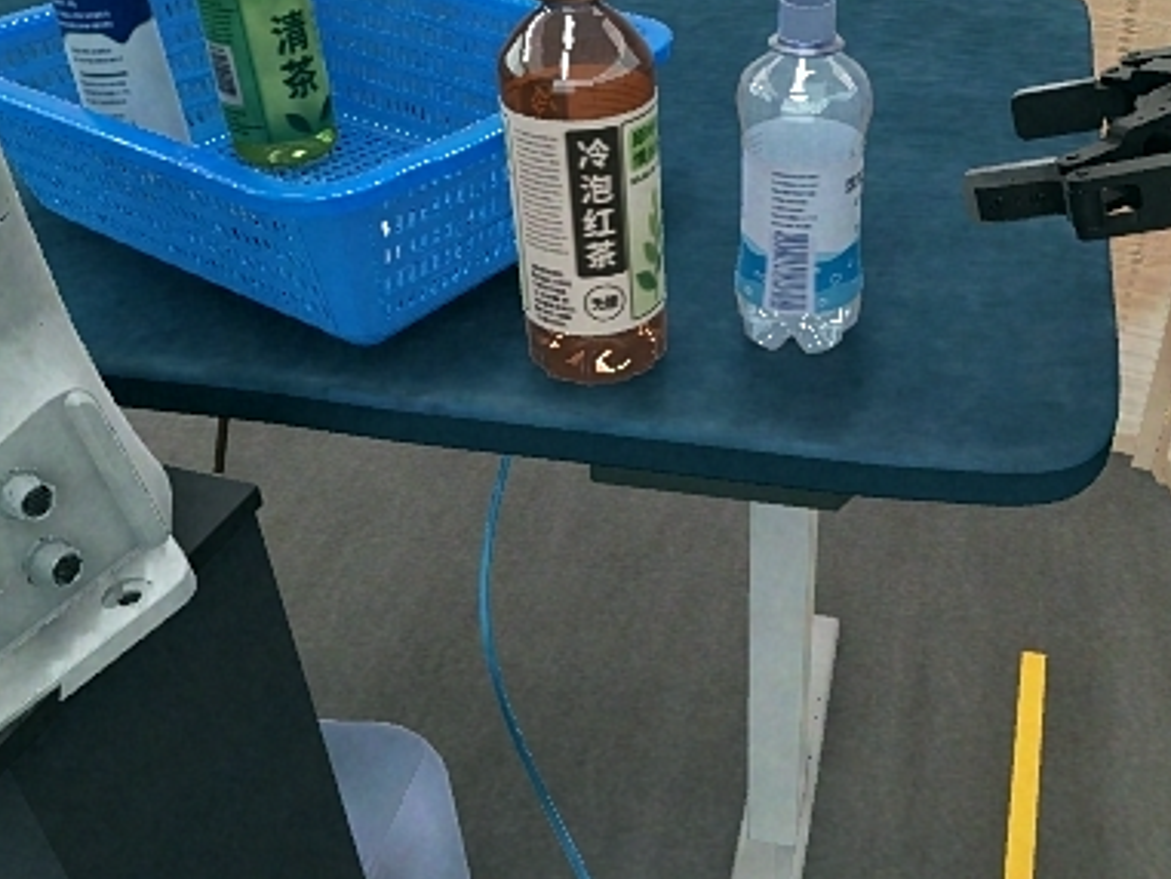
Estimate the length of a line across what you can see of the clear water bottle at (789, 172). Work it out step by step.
Physical size ≈ 5.3 cm
Endpoints: (744, 172), (862, 172)
Size in the image = 862 - 744 = 118 px
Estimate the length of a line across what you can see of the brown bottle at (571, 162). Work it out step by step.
Physical size ≈ 6.4 cm
Endpoints: (507, 166), (657, 159)
Size in the image = √((657 - 507)² + (166 - 159)²) = 150 px
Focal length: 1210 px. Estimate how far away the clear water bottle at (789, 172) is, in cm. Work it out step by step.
Distance from the camera = focal length · physical size / size in the image = 1210 · 5.3 / 118 = 54.3 cm
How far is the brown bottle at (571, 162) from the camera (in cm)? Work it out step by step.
Distance from the camera = focal length · physical size / size in the image = 1210 · 6.4 / 150 = 51.6 cm
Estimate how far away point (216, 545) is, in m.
0.48
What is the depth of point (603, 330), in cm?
54.2
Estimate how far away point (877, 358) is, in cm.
58.6
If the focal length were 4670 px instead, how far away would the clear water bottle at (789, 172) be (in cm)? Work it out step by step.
Distance from the camera = focal length · physical size / size in the image = 4670 · 5.3 / 118 = 209.8 cm
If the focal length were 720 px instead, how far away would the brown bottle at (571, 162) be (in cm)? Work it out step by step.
Distance from the camera = focal length · physical size / size in the image = 720 · 6.4 / 150 = 30.7 cm
